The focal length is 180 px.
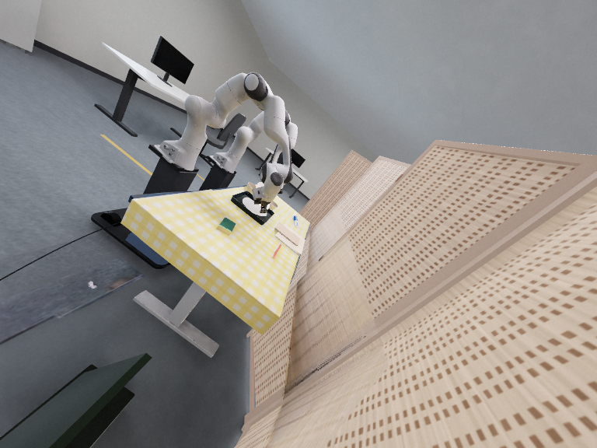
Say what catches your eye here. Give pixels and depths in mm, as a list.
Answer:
- black tray (238, 198): 1259 mm
- large cream notebook (287, 242): 1235 mm

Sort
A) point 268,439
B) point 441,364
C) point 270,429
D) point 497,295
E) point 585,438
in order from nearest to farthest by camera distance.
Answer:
1. point 585,438
2. point 441,364
3. point 497,295
4. point 268,439
5. point 270,429

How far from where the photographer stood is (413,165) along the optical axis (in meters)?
0.91

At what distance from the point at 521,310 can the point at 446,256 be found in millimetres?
288

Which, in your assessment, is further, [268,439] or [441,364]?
[268,439]

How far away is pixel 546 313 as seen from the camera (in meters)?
0.31

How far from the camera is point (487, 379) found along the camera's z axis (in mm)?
300

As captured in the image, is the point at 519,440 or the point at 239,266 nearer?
the point at 519,440

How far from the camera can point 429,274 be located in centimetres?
62.7

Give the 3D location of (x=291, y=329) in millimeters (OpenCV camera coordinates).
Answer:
(-38, 609, 1024)

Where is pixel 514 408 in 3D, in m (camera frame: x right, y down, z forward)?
(0.309, 0.263, 0.253)

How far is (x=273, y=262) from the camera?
0.95 meters

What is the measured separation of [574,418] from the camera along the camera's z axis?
0.21 meters

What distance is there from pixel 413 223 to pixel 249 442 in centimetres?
112.2

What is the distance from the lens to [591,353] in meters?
0.24

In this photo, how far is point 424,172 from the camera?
842mm

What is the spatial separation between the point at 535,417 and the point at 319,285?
31.96 inches

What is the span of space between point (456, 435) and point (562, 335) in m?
0.22
